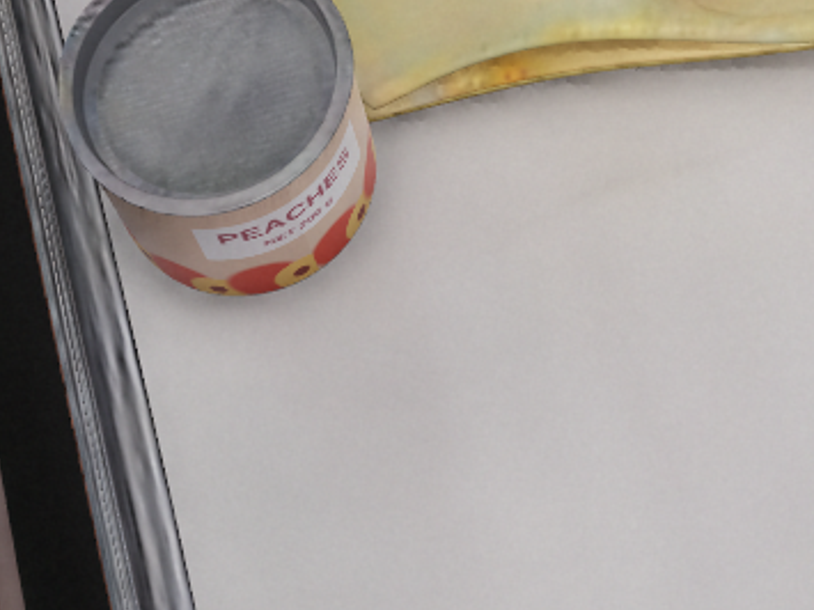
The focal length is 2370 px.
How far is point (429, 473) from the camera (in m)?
0.537
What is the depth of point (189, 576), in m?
0.537
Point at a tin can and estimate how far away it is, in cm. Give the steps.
Location: (218, 157)
Edges: (107, 198), (350, 36)
Size in the image = √((350 − 107)² + (198 − 36)²) = 292 px
Physical size ≈ 6.4 cm
Distance from the camera = focal length × physical size / size in the image = 2370 × 6.4 / 292 = 51.9 cm
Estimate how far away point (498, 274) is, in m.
0.552
